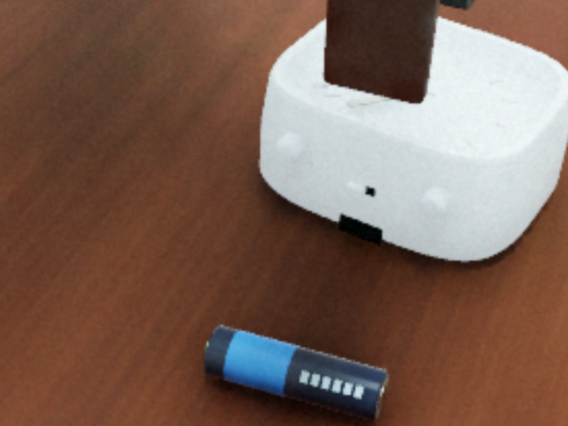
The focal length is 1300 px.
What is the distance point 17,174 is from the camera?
1.412ft

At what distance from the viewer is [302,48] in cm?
42.9

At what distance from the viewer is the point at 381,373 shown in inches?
13.52

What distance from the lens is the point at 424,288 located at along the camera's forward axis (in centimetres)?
39.6

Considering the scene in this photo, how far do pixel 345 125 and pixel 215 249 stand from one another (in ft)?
0.183

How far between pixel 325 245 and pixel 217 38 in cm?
13.3

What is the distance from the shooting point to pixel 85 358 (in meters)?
0.363

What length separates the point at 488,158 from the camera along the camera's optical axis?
0.383 meters

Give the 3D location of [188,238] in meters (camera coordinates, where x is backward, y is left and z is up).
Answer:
(-0.409, 0.029, -0.008)

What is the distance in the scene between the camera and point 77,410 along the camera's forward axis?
0.347 metres

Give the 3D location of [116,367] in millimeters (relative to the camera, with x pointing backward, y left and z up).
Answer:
(-361, 46, -42)

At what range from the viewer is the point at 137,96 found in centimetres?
47.4

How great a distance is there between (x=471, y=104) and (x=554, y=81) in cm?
2.9

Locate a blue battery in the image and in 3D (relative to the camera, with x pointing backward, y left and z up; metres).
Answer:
[244, 364], at (-0.348, 0.010, -0.040)
